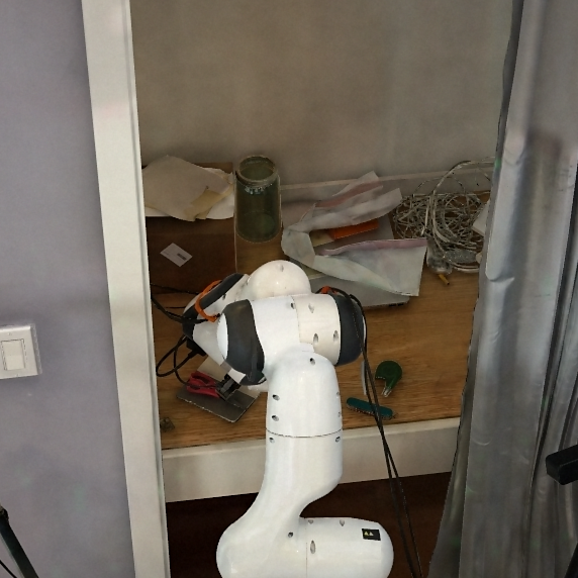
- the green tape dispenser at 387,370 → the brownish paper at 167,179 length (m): 0.57
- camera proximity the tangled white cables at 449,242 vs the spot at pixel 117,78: spot at pixel 117,78
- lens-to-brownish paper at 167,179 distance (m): 3.32
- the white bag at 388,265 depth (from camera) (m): 3.37
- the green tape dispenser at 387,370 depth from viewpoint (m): 3.21
